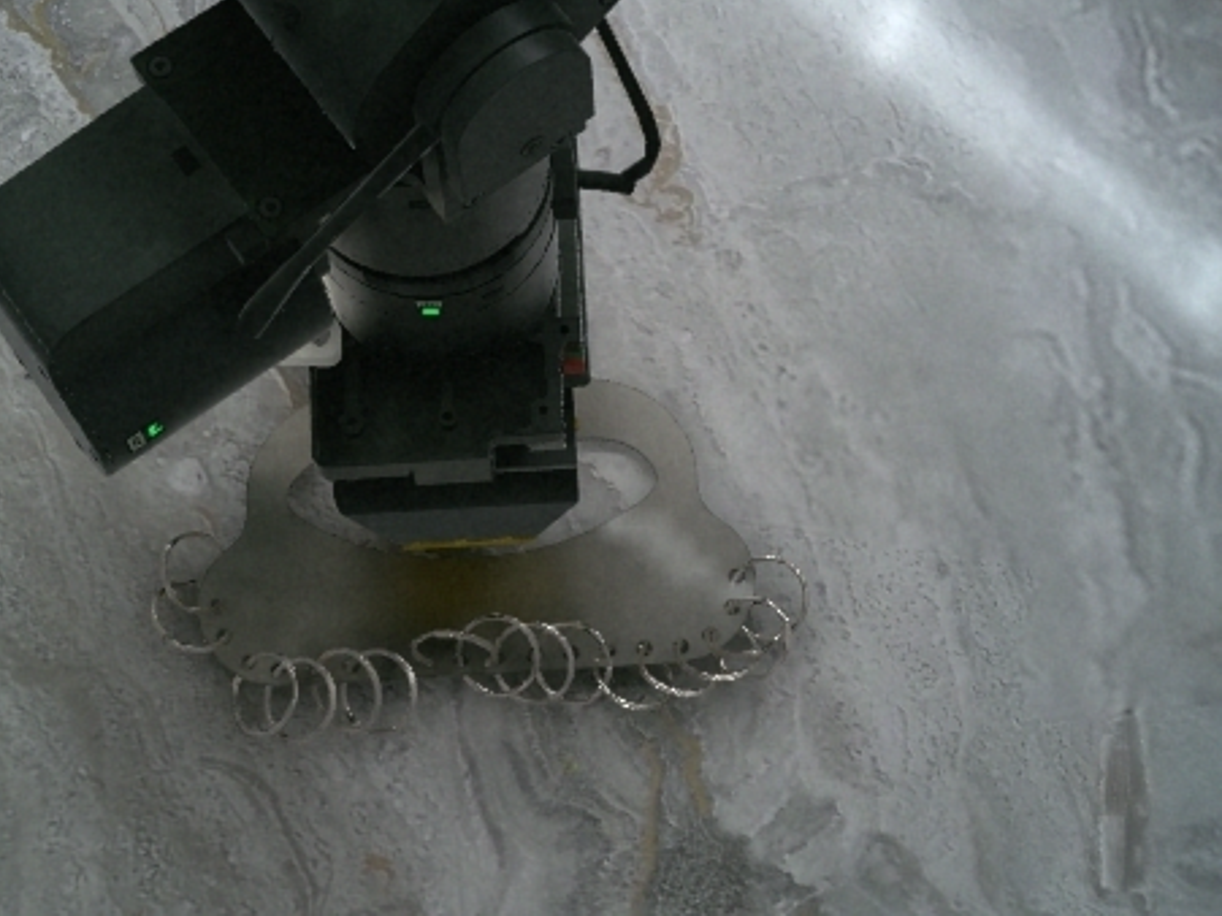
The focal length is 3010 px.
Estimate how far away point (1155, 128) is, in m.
0.84
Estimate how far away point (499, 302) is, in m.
0.68
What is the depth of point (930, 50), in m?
0.85
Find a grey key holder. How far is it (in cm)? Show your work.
Position in the image: (272, 565)
Endpoints: (162, 586), (736, 532)
Apparent size = sqrt((736 - 162)^2 + (586 - 532)^2) = 577 px
Physical size ≈ 15.2 cm
Distance from the camera = focal length * physical size / apparent size = 3010 * 15.2 / 577 = 79.3 cm
